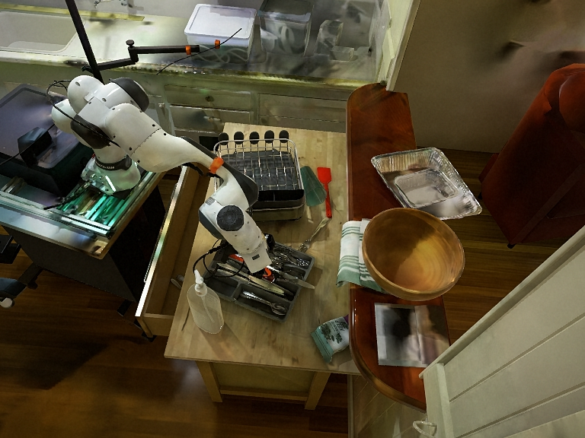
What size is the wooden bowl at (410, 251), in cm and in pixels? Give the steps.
Real size ≈ 27.7 cm
Edges: (364, 231), (459, 278)
Apparent size = √((459 - 364)² + (278 - 231)²) = 106 px
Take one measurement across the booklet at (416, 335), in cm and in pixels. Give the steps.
Real size ≈ 19.0 cm
Edges: (376, 334), (447, 337)
Apparent size = √((447 - 376)² + (337 - 334)²) = 71 px
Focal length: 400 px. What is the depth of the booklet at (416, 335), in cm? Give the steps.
Distance from the camera = focal length · real size / apparent size = 400 · 19.0 / 71 = 107.0 cm
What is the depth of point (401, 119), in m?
1.65
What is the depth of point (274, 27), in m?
2.09
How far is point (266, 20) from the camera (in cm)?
206.5
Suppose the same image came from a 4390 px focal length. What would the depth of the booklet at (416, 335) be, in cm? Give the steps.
Distance from the camera = focal length · real size / apparent size = 4390 · 19.0 / 71 = 1174.8 cm
